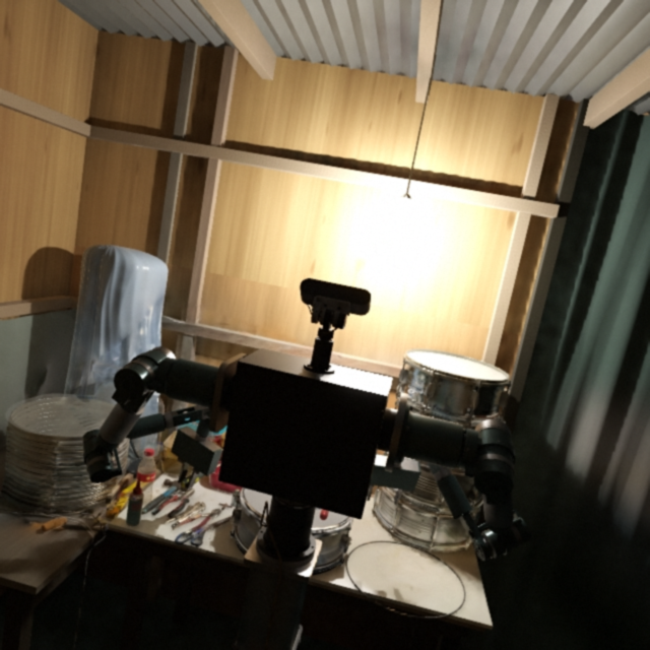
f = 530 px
[request] depth of the metal ring seen at 55,470
[reply] Close to 1.61 m.
[request] what is distance between the metal ring seen at 55,470 and the spot at pixel 451,390
[reply] About 1.26 m.
[request] How far is the spot at pixel 145,344 from me, looking through this camera?
[reply] I'd estimate 2.05 m.
[request] What's the depth to the spot at pixel 581,114?
[reply] The depth is 1.87 m.
[request] How far into the scene is the spot at pixel 468,452, counting from the camera?
[reply] The spot at pixel 468,452 sits about 1.05 m away.
[request] 4.3 m — is the spot at pixel 304,165 closer than that to the camera? Write 1 for yes and 0 for no.
[reply] 1
[request] If I'm looking through this camera, how far away is the spot at pixel 451,390?
[reply] It's about 1.71 m away.
[request] So how far away from us is the spot at pixel 44,298 in this picture?
[reply] Roughly 2.12 m.
